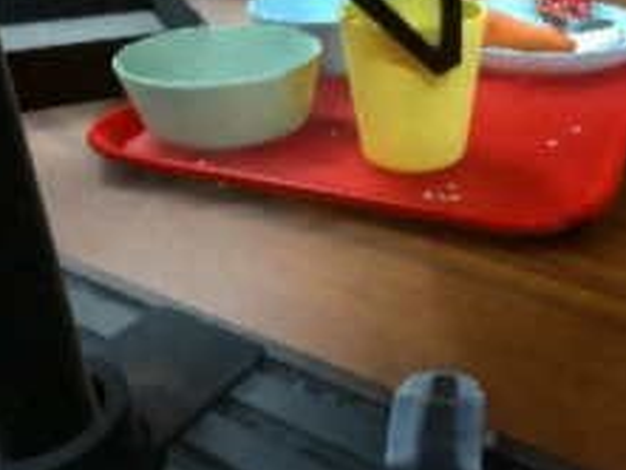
the yellow cup at (386, 106) depth estimate ... 13.8 inches.
camera-to-green bowl at (219, 100) distance ... 15.3 inches.
line length the green bowl at (219, 100) to the yellow cup at (386, 106) ... 3.7 inches.
